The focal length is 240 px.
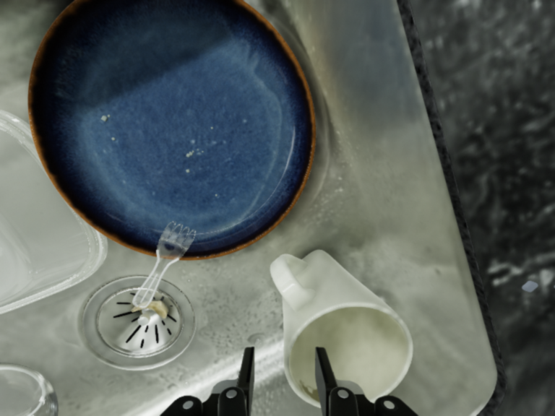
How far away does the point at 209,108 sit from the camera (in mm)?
209

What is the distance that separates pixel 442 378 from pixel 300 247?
0.528 feet

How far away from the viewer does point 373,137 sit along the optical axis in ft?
0.542

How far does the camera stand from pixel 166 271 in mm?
257

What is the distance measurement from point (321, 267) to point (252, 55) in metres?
0.192

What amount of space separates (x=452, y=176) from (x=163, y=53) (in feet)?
0.726

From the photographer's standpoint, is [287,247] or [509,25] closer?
[509,25]

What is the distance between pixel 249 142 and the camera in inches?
8.72

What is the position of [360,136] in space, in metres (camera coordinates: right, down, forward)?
(0.062, -0.053, 0.181)

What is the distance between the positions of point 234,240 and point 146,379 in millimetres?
207

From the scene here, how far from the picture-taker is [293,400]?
0.780 feet

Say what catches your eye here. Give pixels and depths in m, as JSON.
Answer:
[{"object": "food scrap", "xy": [160, 305], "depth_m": 0.276}, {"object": "sink drain strainer", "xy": [130, 326], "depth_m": 0.283}, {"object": "clear plastic fork", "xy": [175, 251], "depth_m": 0.212}]

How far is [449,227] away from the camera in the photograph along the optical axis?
138 mm

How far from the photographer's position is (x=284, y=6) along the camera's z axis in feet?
0.614

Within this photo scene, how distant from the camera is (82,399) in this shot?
26.9 cm

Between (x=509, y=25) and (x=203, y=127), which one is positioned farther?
(x=203, y=127)

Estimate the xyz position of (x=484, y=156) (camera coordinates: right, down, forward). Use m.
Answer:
(0.102, -0.025, 0.118)

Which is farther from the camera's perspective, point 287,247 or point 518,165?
point 287,247
